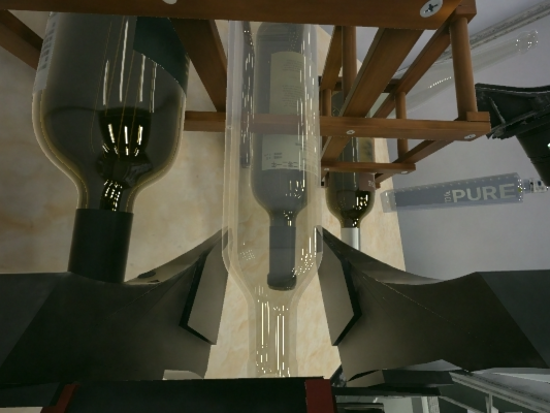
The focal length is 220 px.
Operator: From where the camera is, is the clear glass bottle @ (256, 112) the more distant one compared to the point at (188, 187)?
(A) No (B) Yes
Robot: (A)
Operator: What is the depth value of the point at (342, 328)?
(A) 2.0 in (B) 6.8 in (C) 3.7 in (D) 1.1 in
Robot: (C)
Operator: Depth reading at the point at (457, 59)?
(A) 18.0 in (B) 27.0 in (C) 8.1 in (D) 12.1 in
Robot: (C)
Operator: Measure how far the clear glass bottle @ (256, 112) and the point at (188, 187) are from each other.
(A) 1.3 in (B) 6.1 in (C) 2.9 in (D) 0.6 in
Robot: (B)
Operator: Distance of the point at (49, 167) from the lens?
(A) 1.7 in (B) 12.7 in (C) 3.3 in (D) 6.5 in
Robot: (D)
Operator: How far off is the point at (429, 146) from whoever took this picture?
(A) 20.1 in (B) 9.4 in
Robot: (B)
